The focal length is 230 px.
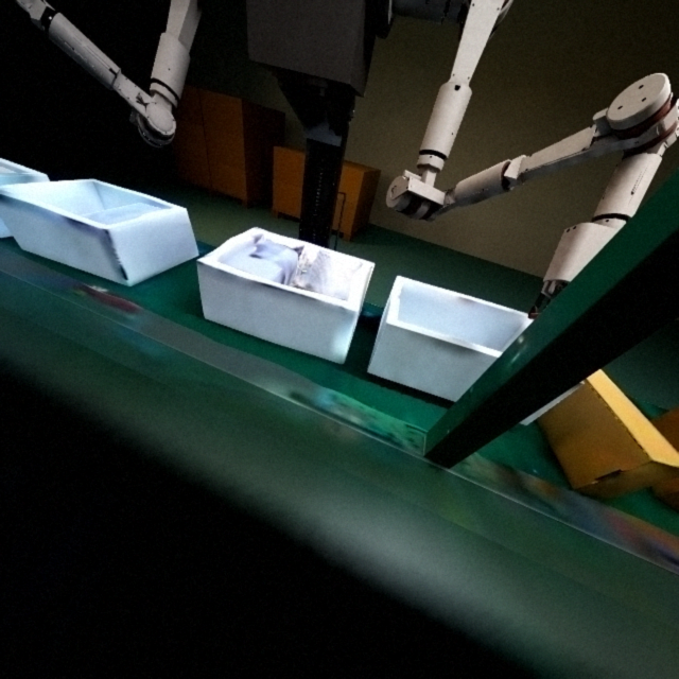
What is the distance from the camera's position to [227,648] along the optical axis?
0.179 metres

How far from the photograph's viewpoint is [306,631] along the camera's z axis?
19.2 cm

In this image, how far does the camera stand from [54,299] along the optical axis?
0.403m

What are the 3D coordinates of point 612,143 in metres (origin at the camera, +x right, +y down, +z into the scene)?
(0.366, -0.263, 0.312)

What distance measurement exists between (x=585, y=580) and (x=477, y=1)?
2.961ft

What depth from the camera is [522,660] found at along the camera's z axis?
20.4cm

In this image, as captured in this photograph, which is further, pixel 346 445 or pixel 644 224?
pixel 346 445

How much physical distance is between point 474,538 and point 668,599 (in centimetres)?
22.0

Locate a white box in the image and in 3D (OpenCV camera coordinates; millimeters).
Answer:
(53, 213), at (-495, -218, 404)

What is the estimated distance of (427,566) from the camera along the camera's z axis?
0.781ft

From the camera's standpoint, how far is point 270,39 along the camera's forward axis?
54.8 centimetres

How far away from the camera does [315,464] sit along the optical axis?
28.9 centimetres

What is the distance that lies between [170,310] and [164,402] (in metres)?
0.210

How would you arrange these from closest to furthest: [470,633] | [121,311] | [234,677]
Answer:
[234,677], [470,633], [121,311]

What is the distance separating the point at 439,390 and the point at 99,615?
0.417 m

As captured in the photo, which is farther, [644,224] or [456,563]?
[456,563]

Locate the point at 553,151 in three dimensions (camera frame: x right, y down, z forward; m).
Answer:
(0.340, -0.299, 0.370)

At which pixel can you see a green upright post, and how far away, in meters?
(556, 352), 0.164 meters

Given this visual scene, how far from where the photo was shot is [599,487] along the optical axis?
31.2 centimetres
